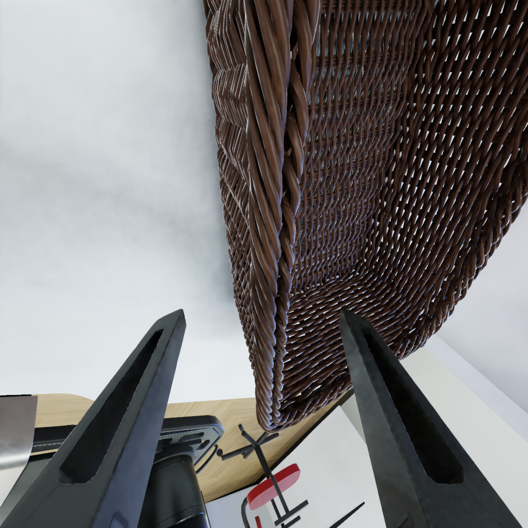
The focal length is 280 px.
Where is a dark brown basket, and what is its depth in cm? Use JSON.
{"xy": [255, 188], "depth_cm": 8.5}
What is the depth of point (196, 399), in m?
0.335
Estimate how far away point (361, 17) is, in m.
0.153
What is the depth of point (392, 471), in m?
0.063
